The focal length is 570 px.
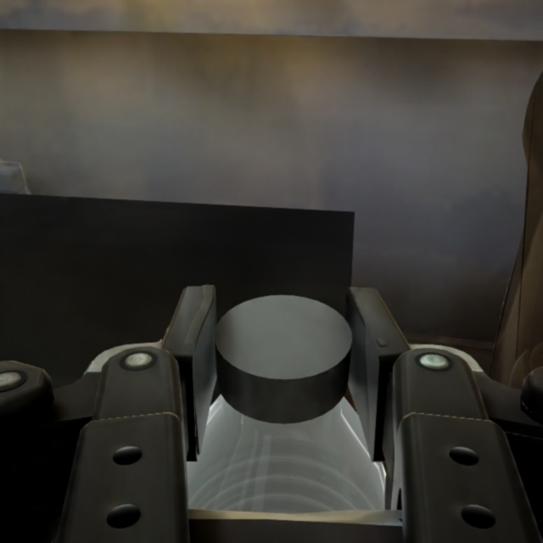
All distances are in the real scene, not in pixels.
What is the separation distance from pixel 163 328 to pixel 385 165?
1.544ft

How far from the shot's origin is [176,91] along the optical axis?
0.840 metres

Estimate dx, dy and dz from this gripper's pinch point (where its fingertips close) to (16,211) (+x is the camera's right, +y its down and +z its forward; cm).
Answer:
(-30.9, -8.5, 55.4)

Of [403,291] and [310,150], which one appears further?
[403,291]

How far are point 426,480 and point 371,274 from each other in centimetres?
88.6

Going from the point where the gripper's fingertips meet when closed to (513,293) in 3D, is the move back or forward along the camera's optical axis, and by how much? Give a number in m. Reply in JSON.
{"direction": "forward", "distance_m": 0.468}

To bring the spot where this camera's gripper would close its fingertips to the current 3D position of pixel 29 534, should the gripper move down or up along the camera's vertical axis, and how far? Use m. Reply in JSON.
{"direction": "down", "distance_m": 0.027}

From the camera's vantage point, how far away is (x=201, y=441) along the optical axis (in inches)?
4.24

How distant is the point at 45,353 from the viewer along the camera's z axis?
467 millimetres

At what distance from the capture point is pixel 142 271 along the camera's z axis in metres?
0.572

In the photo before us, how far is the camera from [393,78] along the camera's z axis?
0.766 metres

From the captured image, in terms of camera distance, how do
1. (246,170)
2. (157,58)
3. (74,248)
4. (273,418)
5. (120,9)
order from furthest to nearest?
1. (246,170)
2. (157,58)
3. (120,9)
4. (74,248)
5. (273,418)

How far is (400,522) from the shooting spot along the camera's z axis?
62 millimetres

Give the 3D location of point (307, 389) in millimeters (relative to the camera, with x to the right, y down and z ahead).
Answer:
(7, 23, 114)

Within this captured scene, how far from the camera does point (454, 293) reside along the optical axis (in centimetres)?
91.6

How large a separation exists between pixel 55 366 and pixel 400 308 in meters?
0.631

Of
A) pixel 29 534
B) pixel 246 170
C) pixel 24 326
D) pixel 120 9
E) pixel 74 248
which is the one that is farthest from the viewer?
pixel 246 170

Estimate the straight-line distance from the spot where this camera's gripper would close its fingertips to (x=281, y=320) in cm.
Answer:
0.9

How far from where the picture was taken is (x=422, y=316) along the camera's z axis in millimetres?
952

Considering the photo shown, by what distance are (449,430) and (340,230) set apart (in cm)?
58.3

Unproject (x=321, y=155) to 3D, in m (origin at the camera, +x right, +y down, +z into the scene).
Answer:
(0.073, -0.170, 0.844)

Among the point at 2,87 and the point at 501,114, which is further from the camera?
the point at 2,87

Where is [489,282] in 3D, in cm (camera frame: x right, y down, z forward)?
(34.0, 1.8, 89.4)

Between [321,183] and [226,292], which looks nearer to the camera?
[226,292]

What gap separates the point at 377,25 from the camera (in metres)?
0.691

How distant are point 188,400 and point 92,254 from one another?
0.532 m

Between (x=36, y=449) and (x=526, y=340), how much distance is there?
1.727ft
